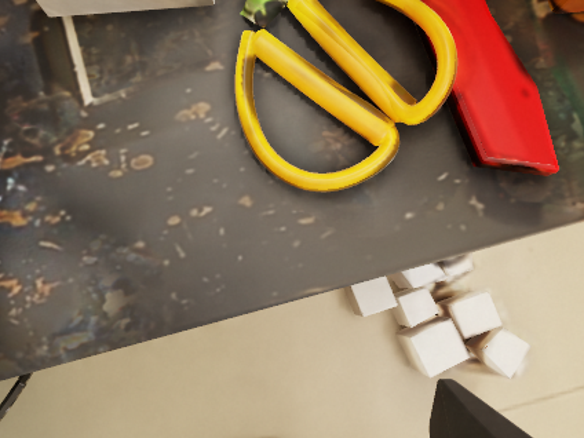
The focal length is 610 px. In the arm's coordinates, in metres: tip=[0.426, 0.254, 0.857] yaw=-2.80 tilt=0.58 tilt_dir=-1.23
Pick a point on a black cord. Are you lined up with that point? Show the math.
Black cord: pixel (0, 412)
Where the gripper would land: (246, 300)
Offset right in the picture ≈ -0.115 m
Offset up in the picture ≈ -0.038 m
Picture right, in the arm's axes = (cos(yaw), sin(yaw)) = (cos(-2.80), sin(-2.80)) = (-0.942, -0.335)
Picture up, in the arm's axes = (-sin(yaw), cos(yaw)) = (0.335, -0.942)
Move = offset right × picture right + offset up × picture up = -0.115 × (-0.942, -0.335) + (-0.038) × (0.335, -0.942) = (0.096, 0.074) m
Target = tip + move = (0.426, 0.254) + (0.096, 0.074) = (0.522, 0.328) m
Length of the move = √(0.096² + 0.074²) = 0.121 m
Lined up (within 0.02 m)? 0.121 ≥ 0.02, so no
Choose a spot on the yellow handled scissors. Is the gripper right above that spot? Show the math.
Yellow handled scissors: pixel (356, 109)
Where the gripper would land: (246, 300)
Offset right in the picture ≈ 0.056 m
Offset up in the picture ≈ 0.105 m
Picture right, in the arm's axes = (cos(yaw), sin(yaw)) = (cos(-2.80), sin(-2.80)) = (-0.942, -0.335)
Picture up, in the arm's axes = (-sin(yaw), cos(yaw)) = (0.335, -0.942)
Move = offset right × picture right + offset up × picture up = 0.056 × (-0.942, -0.335) + 0.105 × (0.335, -0.942) = (-0.018, -0.118) m
Target = tip + move = (0.426, 0.254) + (-0.018, -0.118) = (0.408, 0.136) m
Length of the move = √((-0.018)² + (-0.118)²) = 0.119 m
Lined up (within 0.02 m)? 0.119 ≥ 0.02, so no
